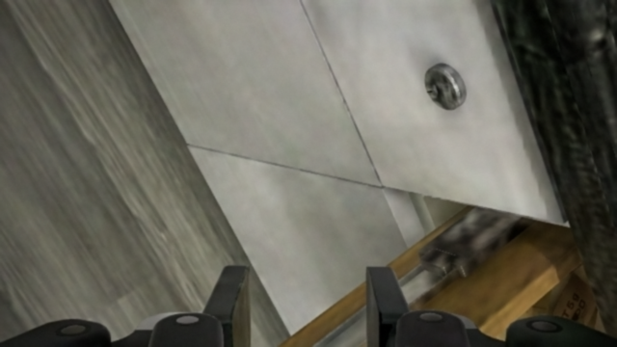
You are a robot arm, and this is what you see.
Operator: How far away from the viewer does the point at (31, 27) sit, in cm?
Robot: Close to 90.3 cm.
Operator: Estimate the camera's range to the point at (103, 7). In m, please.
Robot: Somewhere near 0.946 m.
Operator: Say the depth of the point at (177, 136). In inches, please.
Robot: It's roughly 40.2 in from the lens.
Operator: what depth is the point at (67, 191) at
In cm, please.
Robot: I'd say 95.1 cm.
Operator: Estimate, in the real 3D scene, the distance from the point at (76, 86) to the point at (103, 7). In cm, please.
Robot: About 13.6 cm.
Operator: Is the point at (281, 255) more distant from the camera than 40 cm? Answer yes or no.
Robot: Yes
